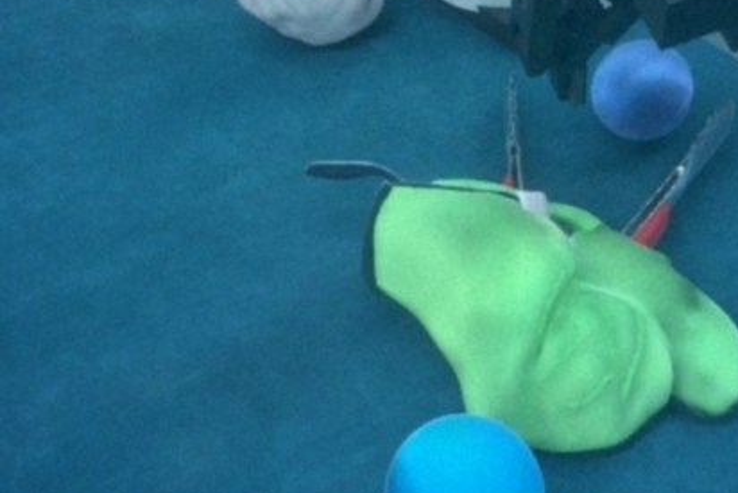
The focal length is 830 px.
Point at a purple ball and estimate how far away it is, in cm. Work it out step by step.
Pixel: (636, 72)
Edges: (605, 126), (677, 53)
Span in the image = sqrt((677 - 605)^2 + (126 - 53)^2) = 103 px
True span ≈ 5.9 cm
Depth = focal length * true span / span in the image = 830 * 5.9 / 103 = 47.5 cm
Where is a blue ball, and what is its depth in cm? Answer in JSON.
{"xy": [471, 468], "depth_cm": 30.0}
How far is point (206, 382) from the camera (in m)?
0.410
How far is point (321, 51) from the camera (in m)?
0.623
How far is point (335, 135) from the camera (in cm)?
54.8
